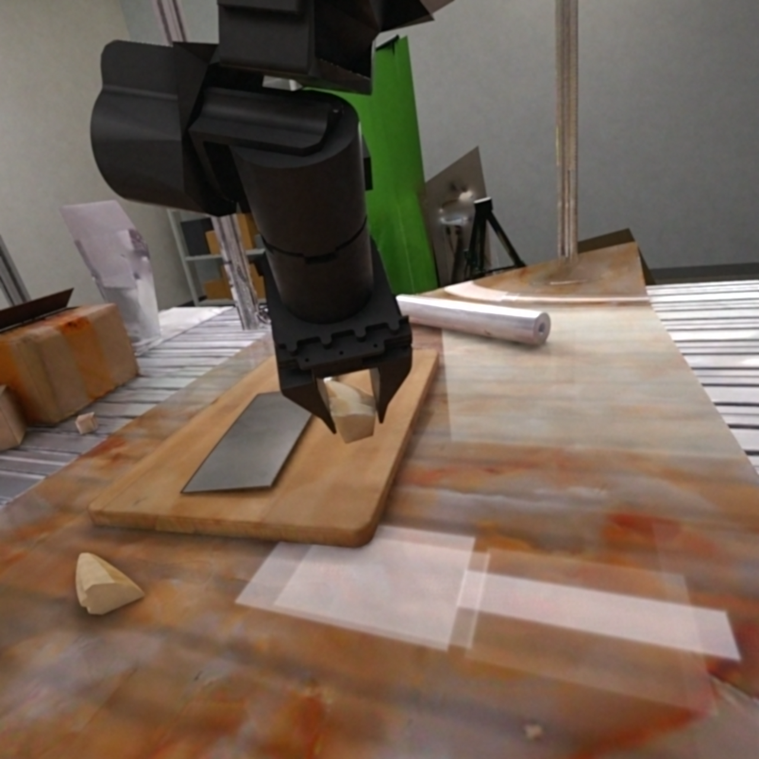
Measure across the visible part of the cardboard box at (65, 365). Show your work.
Actual size ≈ 16.4 cm
Endpoints: (41, 297), (81, 409)
Size in the image = √((81 - 41)² + (409 - 297)²) = 119 px
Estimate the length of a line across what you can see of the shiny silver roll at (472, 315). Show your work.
Actual size ≈ 4.1 cm
Endpoints: (471, 333), (474, 303)
Size in the image = √((474 - 471)² + (333 - 303)²) = 30 px
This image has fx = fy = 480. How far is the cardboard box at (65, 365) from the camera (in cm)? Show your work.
Depth = focal length × actual size / size in the image = 480 × 16.4 / 119 = 66.2 cm
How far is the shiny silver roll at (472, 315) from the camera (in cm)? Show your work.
Depth = focal length × actual size / size in the image = 480 × 4.1 / 30 = 65.6 cm
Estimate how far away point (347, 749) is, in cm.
21.0
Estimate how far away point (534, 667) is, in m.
0.232
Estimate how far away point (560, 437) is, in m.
0.411
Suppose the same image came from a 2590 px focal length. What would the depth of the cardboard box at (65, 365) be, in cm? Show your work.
Depth = focal length × actual size / size in the image = 2590 × 16.4 / 119 = 356.9 cm
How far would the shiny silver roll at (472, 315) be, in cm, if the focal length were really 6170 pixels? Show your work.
Depth = focal length × actual size / size in the image = 6170 × 4.1 / 30 = 843.2 cm
